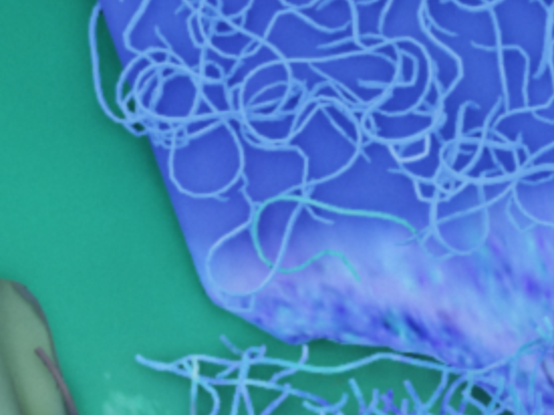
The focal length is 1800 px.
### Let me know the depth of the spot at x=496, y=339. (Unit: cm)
128 cm.

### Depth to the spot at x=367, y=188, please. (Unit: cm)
132 cm.

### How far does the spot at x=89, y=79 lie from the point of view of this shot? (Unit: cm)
143 cm.

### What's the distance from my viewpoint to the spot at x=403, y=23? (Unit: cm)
135 cm.

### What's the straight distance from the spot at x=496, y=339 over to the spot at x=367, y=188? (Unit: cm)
15 cm.

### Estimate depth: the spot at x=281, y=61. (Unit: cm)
131 cm.

